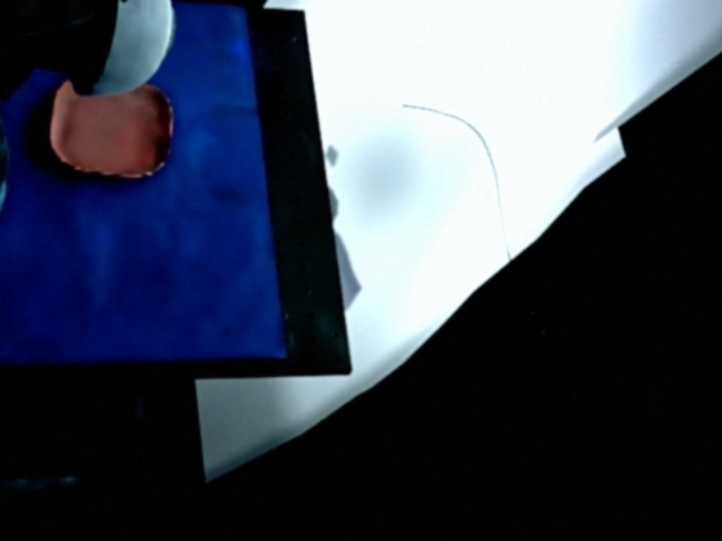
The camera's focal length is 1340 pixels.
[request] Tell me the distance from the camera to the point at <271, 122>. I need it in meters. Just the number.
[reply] 1.60
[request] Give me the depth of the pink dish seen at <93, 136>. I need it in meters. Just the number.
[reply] 1.53
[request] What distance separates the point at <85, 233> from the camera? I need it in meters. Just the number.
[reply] 1.47
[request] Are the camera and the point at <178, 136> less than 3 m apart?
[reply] yes
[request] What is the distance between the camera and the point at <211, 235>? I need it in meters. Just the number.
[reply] 1.51
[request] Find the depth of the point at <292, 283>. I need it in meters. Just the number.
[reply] 1.51
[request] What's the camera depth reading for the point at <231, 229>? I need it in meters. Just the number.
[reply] 1.52
